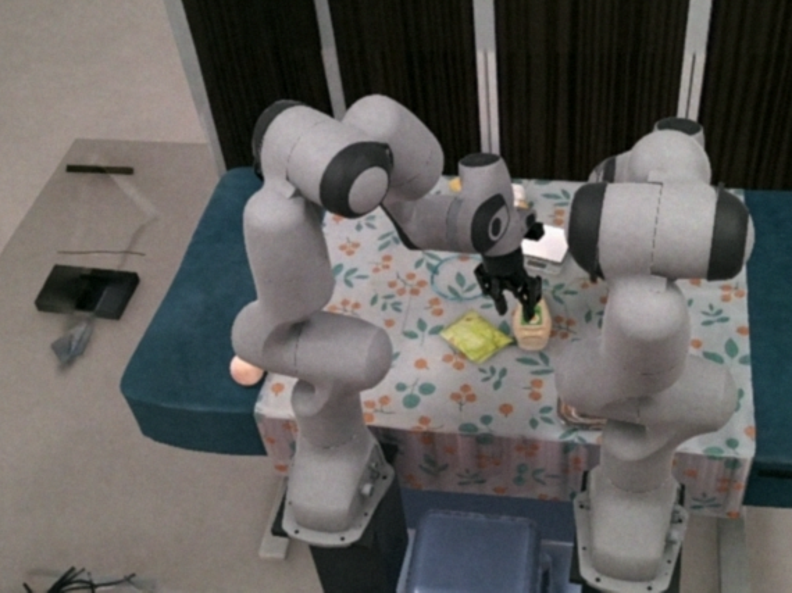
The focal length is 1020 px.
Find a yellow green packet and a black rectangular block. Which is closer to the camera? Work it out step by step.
Yellow green packet: pixel (466, 338), depth: about 197.3 cm
Black rectangular block: pixel (114, 290), depth: about 316.7 cm
Depths: 197.3 < 316.7
Closer: yellow green packet
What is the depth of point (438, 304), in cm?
206.2
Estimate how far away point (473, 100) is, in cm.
265.5
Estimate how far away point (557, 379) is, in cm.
145.2
